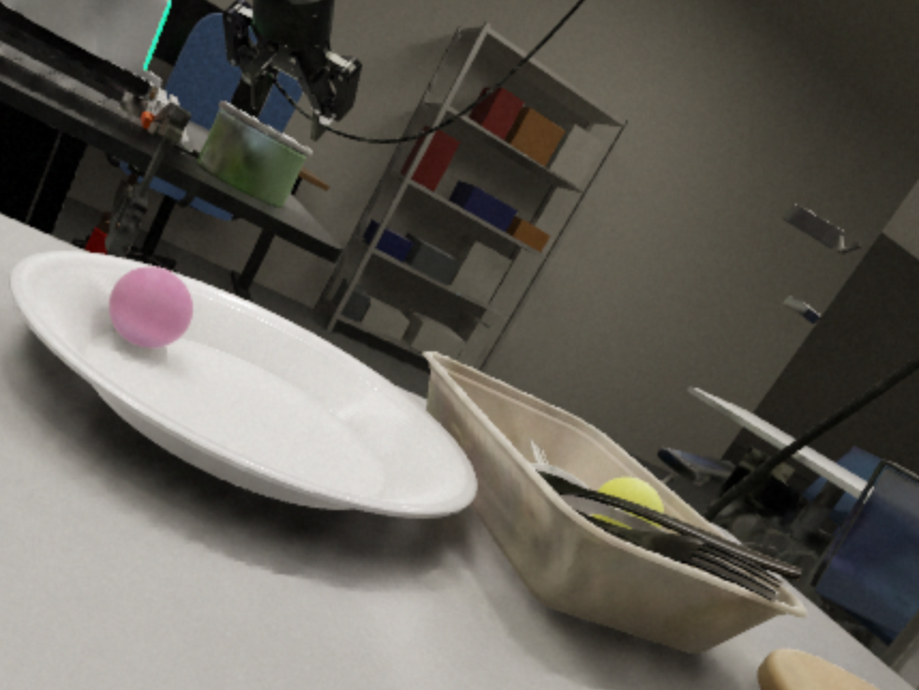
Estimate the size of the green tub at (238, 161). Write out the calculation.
Actual span: about 9.6 cm
Edge pixels: (207, 138), (295, 181)
Apparent span = sqrt((295 - 207)^2 + (181 - 138)^2) = 98 px
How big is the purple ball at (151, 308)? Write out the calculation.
Actual span: about 4.0 cm
Edge pixels: (151, 265), (151, 349)
Apparent span = 349 - 265 = 84 px
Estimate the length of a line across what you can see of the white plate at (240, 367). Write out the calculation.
Actual span: about 20.5 cm
Edge pixels: (11, 278), (466, 506)
Apparent span = sqrt((466 - 11)^2 + (506 - 278)^2) = 509 px
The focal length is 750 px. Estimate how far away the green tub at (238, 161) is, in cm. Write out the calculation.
Depth = focal length * actual span / apparent span = 750 * 9.6 / 98 = 73.5 cm
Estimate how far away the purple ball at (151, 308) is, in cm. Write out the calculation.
Depth = focal length * actual span / apparent span = 750 * 4.0 / 84 = 35.7 cm
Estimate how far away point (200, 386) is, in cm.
36.1
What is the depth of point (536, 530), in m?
0.331
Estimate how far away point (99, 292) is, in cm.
36.8
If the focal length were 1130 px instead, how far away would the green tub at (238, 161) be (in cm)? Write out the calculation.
Depth = focal length * actual span / apparent span = 1130 * 9.6 / 98 = 110.7 cm
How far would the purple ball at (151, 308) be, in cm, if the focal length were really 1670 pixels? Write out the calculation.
Depth = focal length * actual span / apparent span = 1670 * 4.0 / 84 = 79.5 cm
